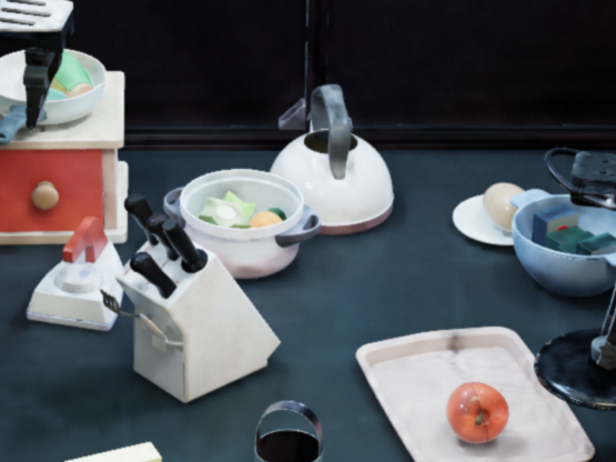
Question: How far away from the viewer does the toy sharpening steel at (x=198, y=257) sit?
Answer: ~2.16 metres

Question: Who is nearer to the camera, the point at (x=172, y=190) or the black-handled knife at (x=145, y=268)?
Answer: The black-handled knife at (x=145, y=268)

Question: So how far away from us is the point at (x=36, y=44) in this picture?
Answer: ~2.17 metres

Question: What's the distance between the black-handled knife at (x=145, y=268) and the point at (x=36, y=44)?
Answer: ~0.21 metres

